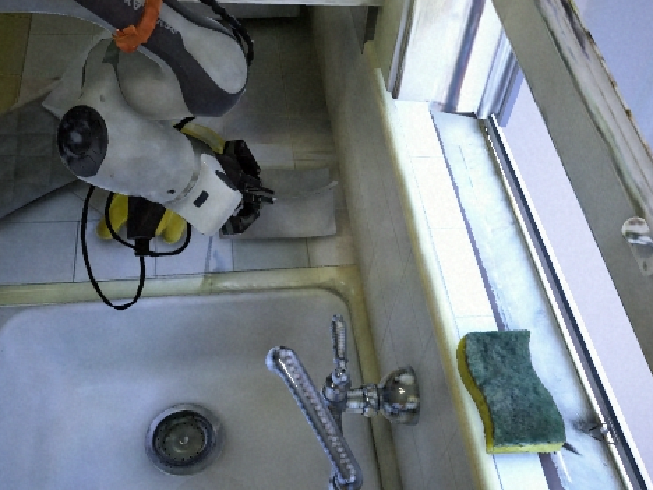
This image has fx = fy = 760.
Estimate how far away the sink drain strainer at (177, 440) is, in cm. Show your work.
Actual size: about 8.3 cm
Endpoints: (161, 457), (203, 416)
Apparent size = sqrt((203 - 161)^2 + (457 - 416)^2) = 59 px
Distance = focal length * actual size / apparent size = 760 * 8.3 / 59 = 106.9 cm
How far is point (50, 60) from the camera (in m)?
1.304
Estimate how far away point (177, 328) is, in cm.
110.5
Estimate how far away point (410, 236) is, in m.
0.837
